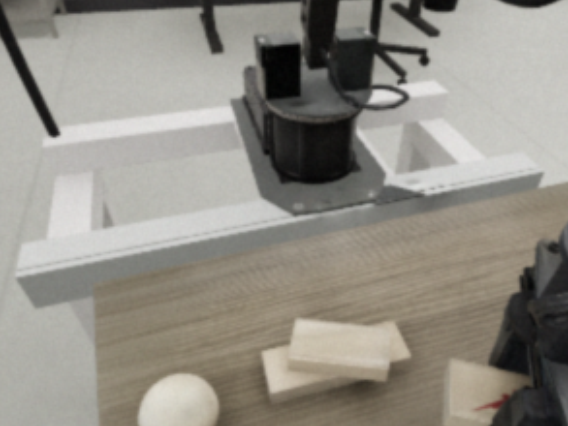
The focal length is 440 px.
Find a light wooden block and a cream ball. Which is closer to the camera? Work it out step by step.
Light wooden block: pixel (320, 339), depth ≈ 26.9 cm
Cream ball: pixel (171, 407), depth ≈ 22.3 cm
Compare the depths: 22.3 < 26.9
Closer: cream ball
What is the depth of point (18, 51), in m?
0.44
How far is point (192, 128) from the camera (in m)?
0.53
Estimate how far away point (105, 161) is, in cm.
51.8
